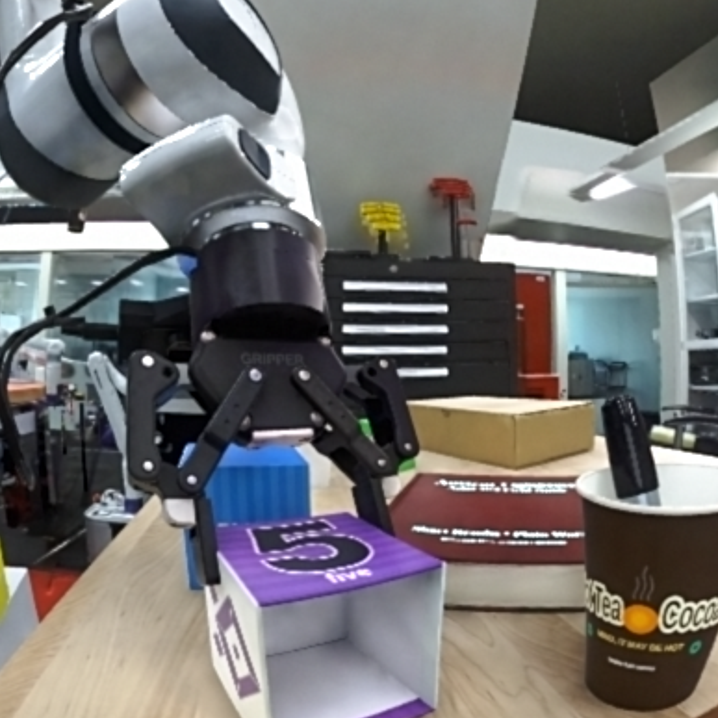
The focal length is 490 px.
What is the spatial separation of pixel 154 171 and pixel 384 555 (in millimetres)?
197

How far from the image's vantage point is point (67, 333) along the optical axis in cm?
27.6

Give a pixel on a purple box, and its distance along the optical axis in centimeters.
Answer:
(316, 616), 24.5 centimeters

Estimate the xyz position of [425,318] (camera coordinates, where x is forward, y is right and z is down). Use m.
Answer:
(1.187, 0.162, -0.099)

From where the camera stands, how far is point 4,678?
0.170 meters

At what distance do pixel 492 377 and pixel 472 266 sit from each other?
28.5 centimetres

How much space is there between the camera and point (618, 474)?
0.693ft

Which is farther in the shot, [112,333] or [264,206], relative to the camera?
[112,333]

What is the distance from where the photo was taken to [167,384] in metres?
0.208

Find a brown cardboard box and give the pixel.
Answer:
(470,431)

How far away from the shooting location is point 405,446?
253mm

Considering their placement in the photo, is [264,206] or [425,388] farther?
[425,388]

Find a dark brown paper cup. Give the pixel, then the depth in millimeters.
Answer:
(633, 590), 163 millimeters

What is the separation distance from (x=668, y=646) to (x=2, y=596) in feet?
2.986

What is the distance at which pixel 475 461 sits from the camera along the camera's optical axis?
770 mm

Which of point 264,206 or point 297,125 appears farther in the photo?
point 297,125

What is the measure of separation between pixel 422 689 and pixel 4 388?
0.271 m

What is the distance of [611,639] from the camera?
0.564 feet

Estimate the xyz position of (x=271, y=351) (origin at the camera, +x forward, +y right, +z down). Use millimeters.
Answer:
(244, -43, -3)

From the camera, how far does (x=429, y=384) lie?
1.183 m
